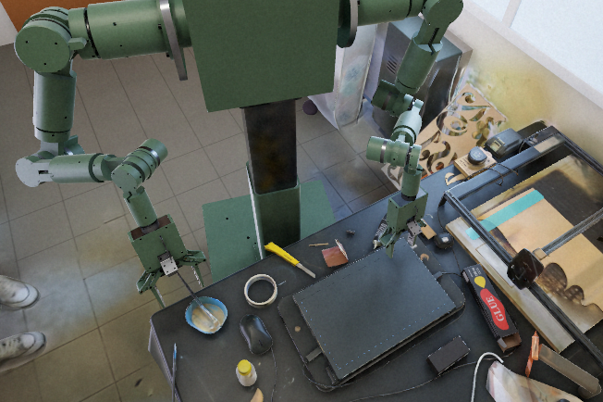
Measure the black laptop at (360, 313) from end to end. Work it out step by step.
Physical span ≈ 40.0 cm
Opposite edges: (314, 338), (441, 272)
Apparent span = √((441 - 314)² + (338 - 272)²) = 143 px
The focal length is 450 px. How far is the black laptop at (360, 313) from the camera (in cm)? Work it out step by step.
Distance from the camera = focal length · physical span / apparent span = 450 · 40.0 / 143 = 125.9 cm
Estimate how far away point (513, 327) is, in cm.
116.9
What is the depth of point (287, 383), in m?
1.09
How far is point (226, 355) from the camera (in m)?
1.12
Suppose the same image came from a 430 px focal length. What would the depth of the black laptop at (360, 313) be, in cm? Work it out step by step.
Distance from the camera = focal length · physical span / apparent span = 430 · 40.0 / 143 = 120.3 cm
